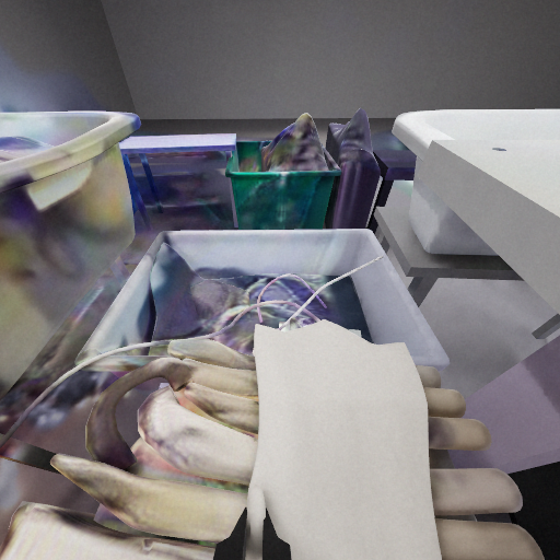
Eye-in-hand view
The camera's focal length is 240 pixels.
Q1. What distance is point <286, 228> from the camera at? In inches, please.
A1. 59.1 in

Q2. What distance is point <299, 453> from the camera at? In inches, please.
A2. 6.0 in

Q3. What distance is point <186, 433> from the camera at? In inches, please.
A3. 6.3 in

